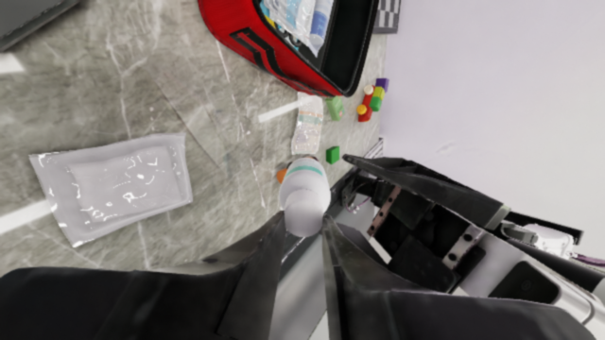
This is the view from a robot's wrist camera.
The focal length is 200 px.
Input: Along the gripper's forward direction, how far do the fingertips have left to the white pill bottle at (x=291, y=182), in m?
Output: 0.028 m
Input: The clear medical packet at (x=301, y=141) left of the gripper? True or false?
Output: true
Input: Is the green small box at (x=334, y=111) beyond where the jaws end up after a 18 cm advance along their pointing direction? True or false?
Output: true
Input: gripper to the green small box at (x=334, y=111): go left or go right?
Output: right
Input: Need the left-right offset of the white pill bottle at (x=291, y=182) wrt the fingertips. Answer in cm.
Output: 1.0 cm to the left
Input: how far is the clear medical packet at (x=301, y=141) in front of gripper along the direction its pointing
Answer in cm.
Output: 25.2 cm
